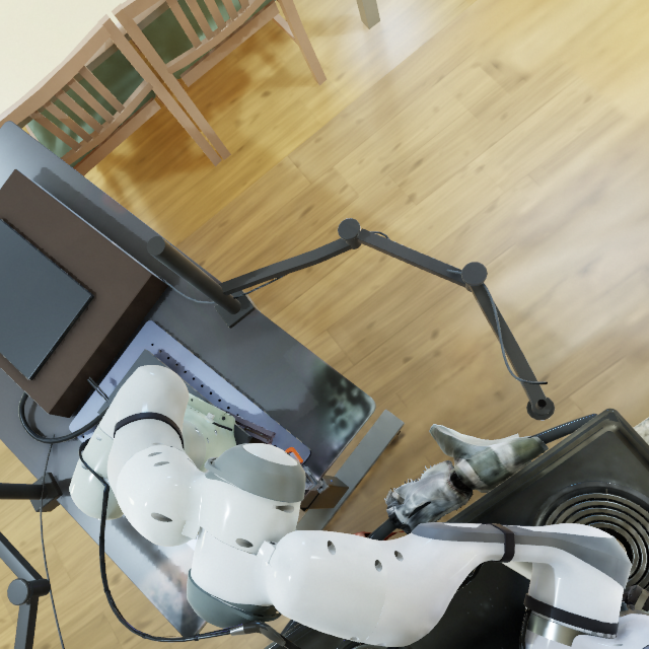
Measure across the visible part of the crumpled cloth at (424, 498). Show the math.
Real size ≈ 15.1 cm
Opposite edges: (390, 520), (459, 477)
Size in the image = √((459 − 390)² + (520 − 477)²) = 81 px
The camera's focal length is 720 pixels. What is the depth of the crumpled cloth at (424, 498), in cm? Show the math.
Distance from the camera = focal length × real size / size in the image = 720 × 15.1 / 81 = 134.2 cm
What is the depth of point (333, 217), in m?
2.457
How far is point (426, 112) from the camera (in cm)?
243.0
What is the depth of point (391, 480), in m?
2.195
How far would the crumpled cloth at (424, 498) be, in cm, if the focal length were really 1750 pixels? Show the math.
Distance from the camera = focal length × real size / size in the image = 1750 × 15.1 / 81 = 326.2 cm
